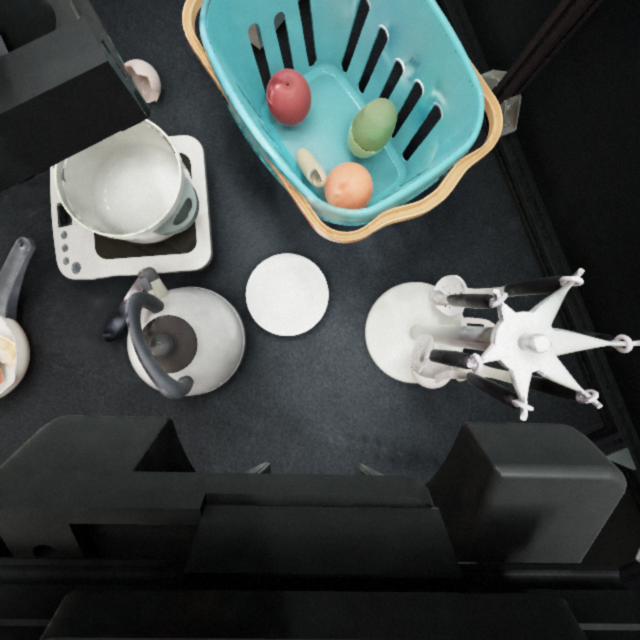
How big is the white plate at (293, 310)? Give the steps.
Real size ≈ 9.8 cm
Edge pixels: (258, 265), (316, 323)
Size in pixels = √((316 − 258)² + (323 − 265)²) = 82 px
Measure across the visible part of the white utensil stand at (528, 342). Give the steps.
Real size ≈ 23.5 cm
Edge pixels: (366, 343), (625, 342)
Size in pixels = √((625 − 366)² + (343 − 342)²) = 259 px
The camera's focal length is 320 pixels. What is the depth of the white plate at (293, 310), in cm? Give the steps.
Depth = focal length × real size ÷ size in pixels = 320 × 9.8 ÷ 82 = 38.2 cm
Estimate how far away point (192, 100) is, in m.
0.395
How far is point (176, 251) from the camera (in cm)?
35.9
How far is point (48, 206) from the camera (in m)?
0.390
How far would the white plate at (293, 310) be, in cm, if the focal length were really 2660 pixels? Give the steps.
Depth = focal length × real size ÷ size in pixels = 2660 × 9.8 ÷ 82 = 317.9 cm
